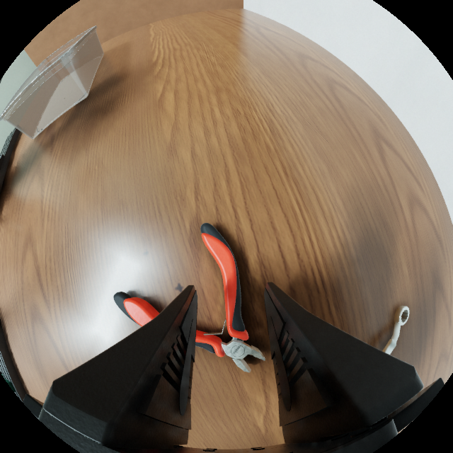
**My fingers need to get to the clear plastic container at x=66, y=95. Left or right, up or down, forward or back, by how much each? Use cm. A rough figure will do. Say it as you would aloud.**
Twenty-seven centimetres left, twenty centimetres up, eighteen centimetres forward.

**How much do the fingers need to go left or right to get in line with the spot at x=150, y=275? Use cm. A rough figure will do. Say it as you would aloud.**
Six centimetres left.

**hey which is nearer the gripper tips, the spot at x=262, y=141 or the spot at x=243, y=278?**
The spot at x=243, y=278.

